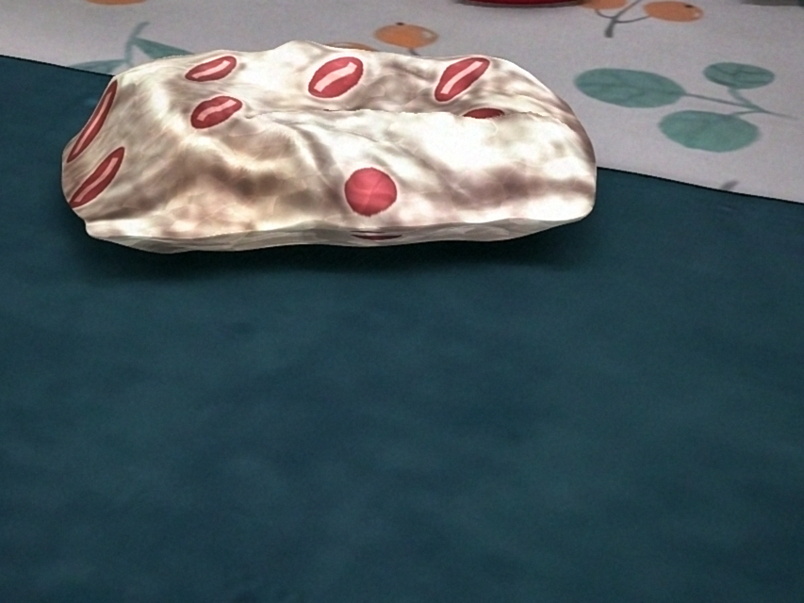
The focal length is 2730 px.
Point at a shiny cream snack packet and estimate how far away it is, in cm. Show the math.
Location: (460, 122)
Edge pixels: (63, 152), (588, 134)
Size in pixels = √((588 - 63)² + (152 - 134)²) = 525 px
Real size ≈ 15.5 cm
Depth = focal length × real size / size in pixels = 2730 × 15.5 / 525 = 80.6 cm
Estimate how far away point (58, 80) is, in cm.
89.3
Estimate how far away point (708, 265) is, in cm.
78.3
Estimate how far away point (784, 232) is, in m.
0.804
